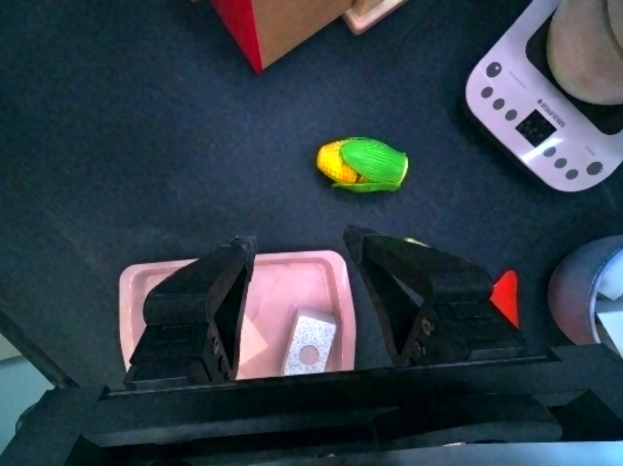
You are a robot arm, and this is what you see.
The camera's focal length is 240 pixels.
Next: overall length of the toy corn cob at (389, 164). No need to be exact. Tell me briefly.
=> Around 0.06 meters, longest side.
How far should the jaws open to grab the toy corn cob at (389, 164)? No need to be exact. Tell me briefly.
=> Close to 0.03 meters.
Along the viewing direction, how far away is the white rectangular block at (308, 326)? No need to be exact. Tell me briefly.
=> Estimated at 0.22 meters.
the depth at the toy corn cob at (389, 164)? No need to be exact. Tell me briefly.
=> It's 0.20 meters away.
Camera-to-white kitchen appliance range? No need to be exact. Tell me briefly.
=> Maybe 0.21 meters.
